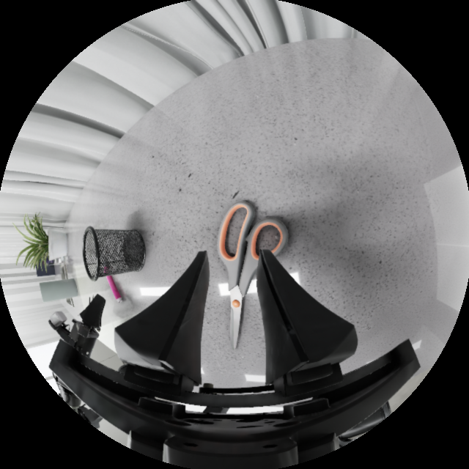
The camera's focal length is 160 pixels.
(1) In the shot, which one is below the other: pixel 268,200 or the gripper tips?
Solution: the gripper tips
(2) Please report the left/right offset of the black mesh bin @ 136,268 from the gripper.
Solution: 17.5 centimeters left
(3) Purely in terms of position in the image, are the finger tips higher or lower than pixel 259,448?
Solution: higher
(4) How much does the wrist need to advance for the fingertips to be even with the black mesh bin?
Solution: 10.7 centimeters
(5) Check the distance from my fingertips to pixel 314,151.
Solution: 15.5 centimeters
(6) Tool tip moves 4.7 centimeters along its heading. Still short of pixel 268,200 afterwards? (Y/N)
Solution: Y
